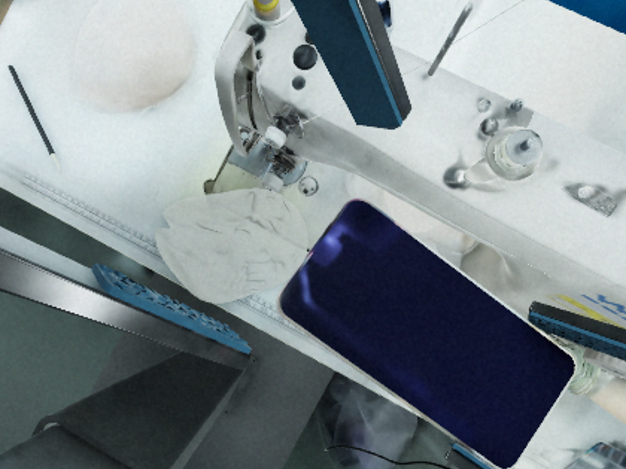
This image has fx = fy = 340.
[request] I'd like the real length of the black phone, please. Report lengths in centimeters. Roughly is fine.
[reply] The longest measurement of the black phone is around 16cm.
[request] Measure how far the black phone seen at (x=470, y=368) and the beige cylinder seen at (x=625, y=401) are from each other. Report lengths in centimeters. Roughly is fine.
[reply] The straight-line distance between the black phone seen at (x=470, y=368) and the beige cylinder seen at (x=625, y=401) is 28cm.
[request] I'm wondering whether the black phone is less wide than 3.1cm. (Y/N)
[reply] N
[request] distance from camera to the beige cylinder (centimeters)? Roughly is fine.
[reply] Looking through the camera, the beige cylinder is about 32cm away.
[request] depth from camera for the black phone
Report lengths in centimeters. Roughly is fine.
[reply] The picture puts the black phone at a depth of 18cm.
